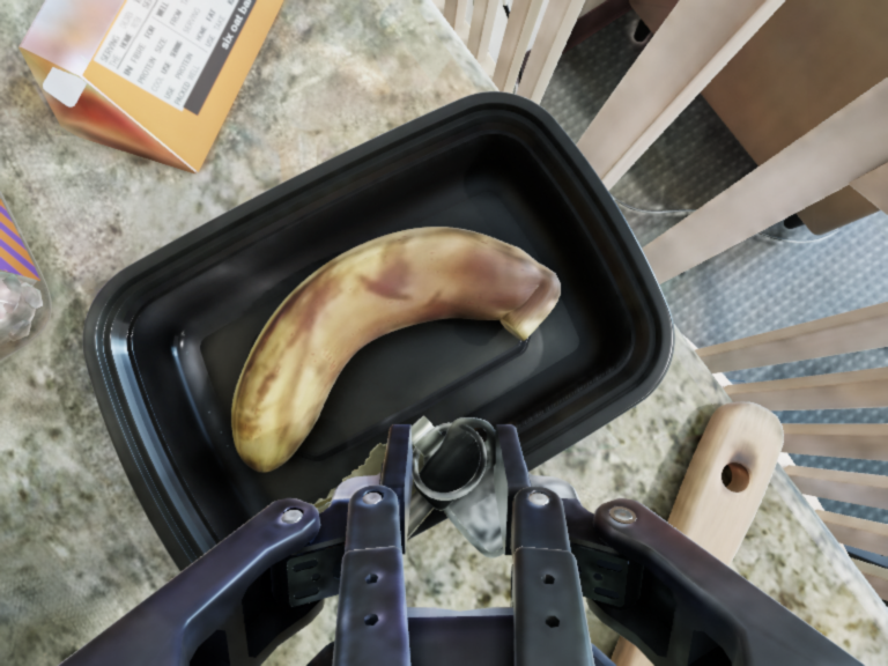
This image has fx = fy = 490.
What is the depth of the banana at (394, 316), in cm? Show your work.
Actual size: about 13.9 cm
Endpoints: (232, 400), (522, 251)
Size in pixels = sqrt((522 - 232)^2 + (400 - 251)^2) = 326 px
Depth = focal length * actual size / size in pixels = 490 * 13.9 / 326 = 20.9 cm
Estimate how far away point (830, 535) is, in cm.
23.6
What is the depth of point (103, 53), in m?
0.221
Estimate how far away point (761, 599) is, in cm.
9.1
